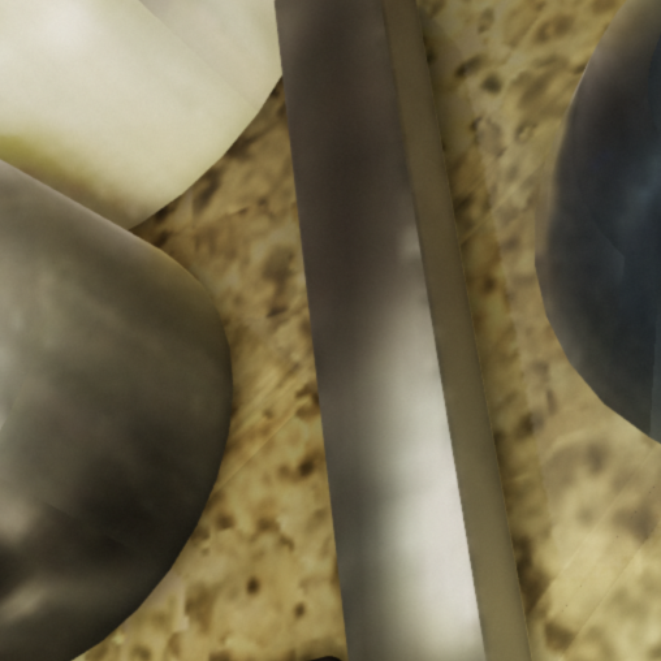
Prompt: If I'm looking through this camera, how far away is the grey rectangular bar at column 467, row 608?
Response: Approx. 29.5 centimetres

Prompt: Please determine how far apart the rounded grey container at column 30, row 488 and the grey rectangular bar at column 467, row 608 are.
Response: Approx. 10.2 centimetres

Prompt: What distance is the rounded grey container at column 30, row 488 from the camera at?
Response: Approx. 34.2 centimetres

Prompt: Which would the camera see as farther away: the spot at column 515, row 532 or the spot at column 510, row 115?
Response: The spot at column 510, row 115

Prompt: what is distance of the spot at column 570, row 388 to the camera
Response: Approx. 33.3 centimetres

